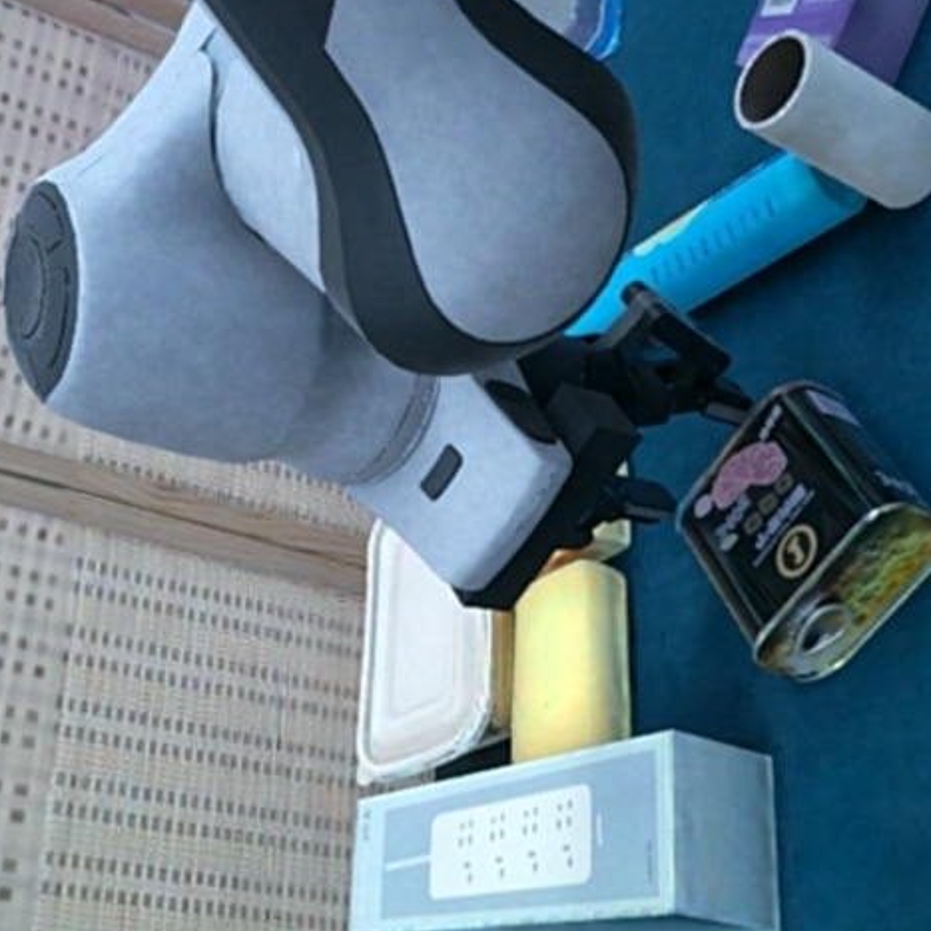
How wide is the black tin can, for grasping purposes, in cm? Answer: Best guess: 9.3 cm.
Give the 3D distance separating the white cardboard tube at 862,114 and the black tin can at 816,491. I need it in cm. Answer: Somewhere around 17.1 cm.
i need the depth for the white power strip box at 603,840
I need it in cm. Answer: Roughly 61.3 cm from the viewpoint.
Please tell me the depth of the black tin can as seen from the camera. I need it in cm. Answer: The depth is 58.4 cm.
